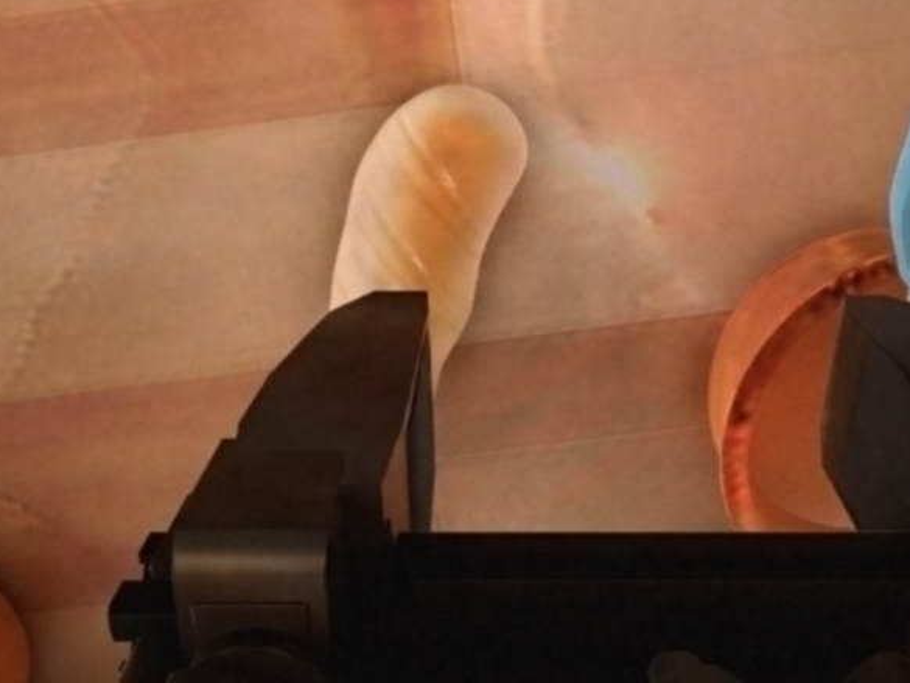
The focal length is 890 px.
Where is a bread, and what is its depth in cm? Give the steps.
Pixel: (464, 175)
Endpoints: (348, 205), (482, 255)
Size in the image = √((482 - 348)² + (255 - 205)²) = 143 px
Physical size ≈ 3.1 cm
Depth = focal length × physical size / size in the image = 890 × 3.1 / 143 = 19.3 cm
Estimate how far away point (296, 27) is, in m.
0.198
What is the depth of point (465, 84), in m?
0.202
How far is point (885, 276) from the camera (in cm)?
17.5
